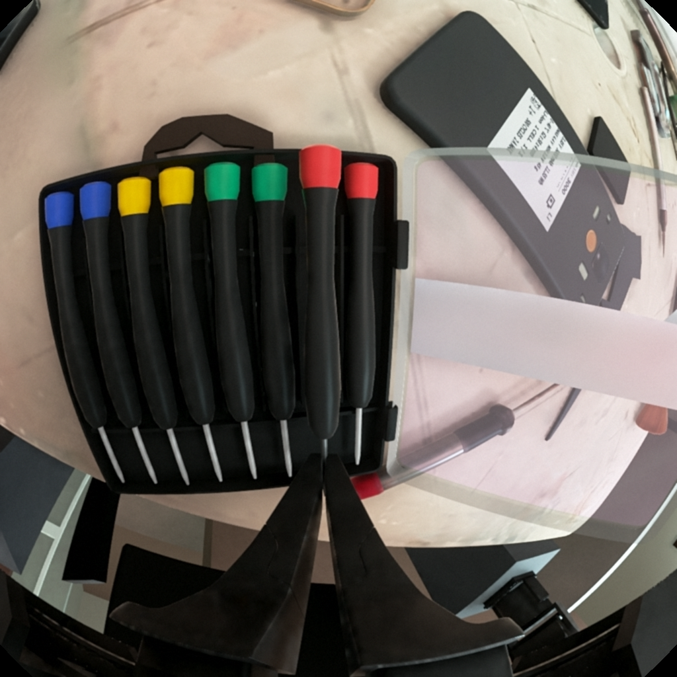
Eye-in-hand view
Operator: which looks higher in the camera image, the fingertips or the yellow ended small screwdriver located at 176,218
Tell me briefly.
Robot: In the camera image, the yellow ended small screwdriver located at 176,218 appears higher than the fingertips.
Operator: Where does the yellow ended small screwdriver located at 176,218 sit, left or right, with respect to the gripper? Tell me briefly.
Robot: Left, as far as I can tell.
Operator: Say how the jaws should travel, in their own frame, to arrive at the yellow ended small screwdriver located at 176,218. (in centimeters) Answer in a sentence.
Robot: Move the gripper 4.0 cm left, 8.1 cm up and 1.0 cm forward.
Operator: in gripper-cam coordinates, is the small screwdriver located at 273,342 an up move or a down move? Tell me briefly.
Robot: Camera frame says up.
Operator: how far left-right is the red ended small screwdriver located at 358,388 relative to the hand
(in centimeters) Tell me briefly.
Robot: Should be 1.2 cm right.
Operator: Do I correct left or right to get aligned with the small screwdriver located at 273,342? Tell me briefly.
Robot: That's left.
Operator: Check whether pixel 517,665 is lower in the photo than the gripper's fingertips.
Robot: Yes.
